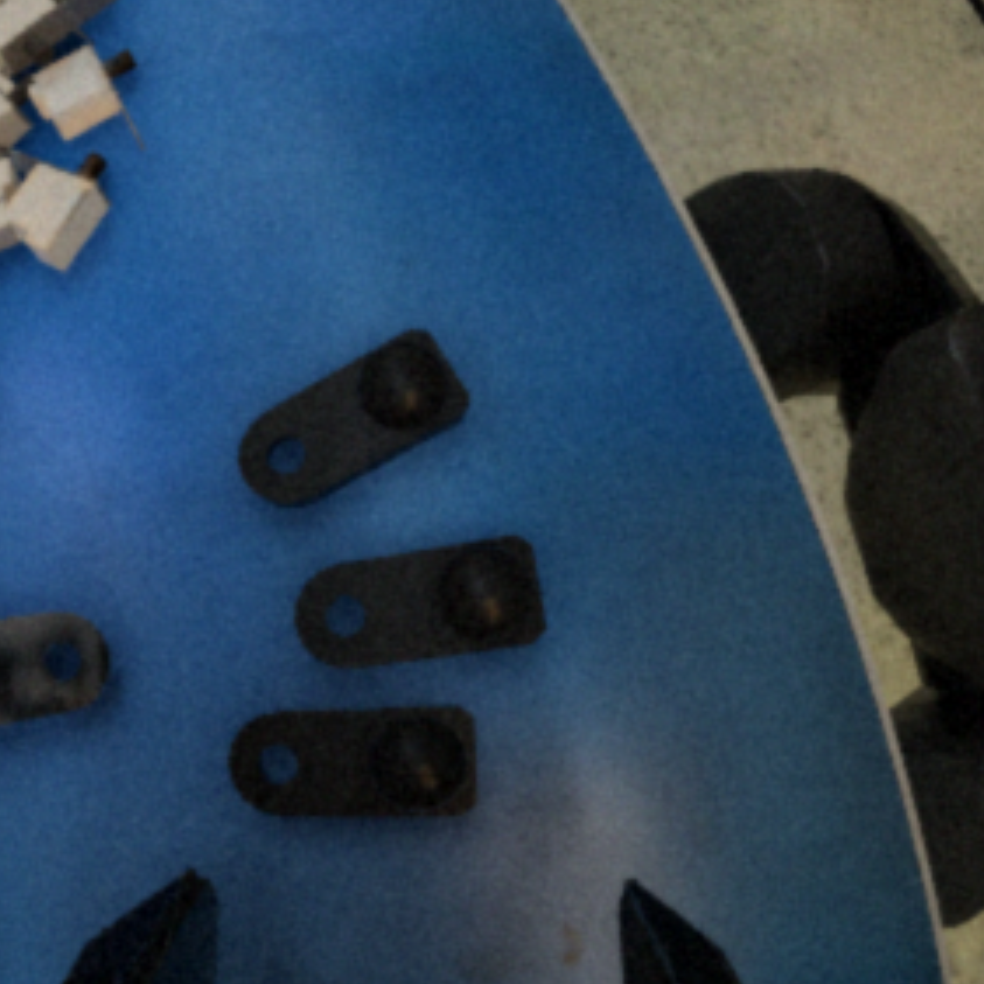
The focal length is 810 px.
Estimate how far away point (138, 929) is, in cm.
8.8
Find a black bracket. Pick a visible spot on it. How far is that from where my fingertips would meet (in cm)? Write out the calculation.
Where the fingertips would meet: pixel (411, 894), depth ≈ 10.6 cm
Black bracket: pixel (386, 744), depth ≈ 13.1 cm
Ahead = object depth − fingertip depth = 13.1 − 10.6 = 2.5 cm
Right of the fingertips ≈ -0.5 cm
Down from the fingertips ≈ -1.6 cm
Straight-line distance = √(ahead² + right² + down²) = √(2.5² + (-0.5)² + (-1.6)²) = 3.0 cm
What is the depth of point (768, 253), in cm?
27.5
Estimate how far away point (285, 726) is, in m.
0.136
